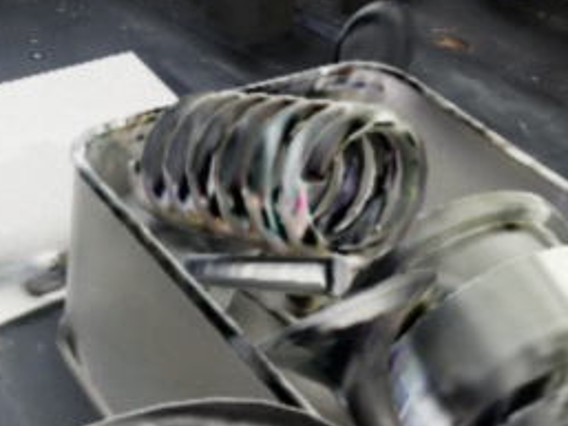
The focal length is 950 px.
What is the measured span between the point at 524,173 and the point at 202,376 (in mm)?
63

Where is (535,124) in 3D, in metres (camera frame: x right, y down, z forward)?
(0.062, -0.022, 0.239)

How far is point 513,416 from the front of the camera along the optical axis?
0.106 meters

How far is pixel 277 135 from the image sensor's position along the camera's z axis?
118 millimetres

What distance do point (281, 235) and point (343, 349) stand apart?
0.064ft

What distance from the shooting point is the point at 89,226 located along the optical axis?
13.2 cm

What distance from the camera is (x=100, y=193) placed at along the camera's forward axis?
0.125 metres

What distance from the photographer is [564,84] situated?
26.0 centimetres

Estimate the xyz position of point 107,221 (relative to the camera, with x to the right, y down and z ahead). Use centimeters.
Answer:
(-2.4, 0.1, 12.7)

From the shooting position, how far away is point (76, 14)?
25.4 centimetres

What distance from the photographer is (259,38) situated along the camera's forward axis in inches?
8.95

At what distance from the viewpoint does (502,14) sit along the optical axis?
29.3 centimetres
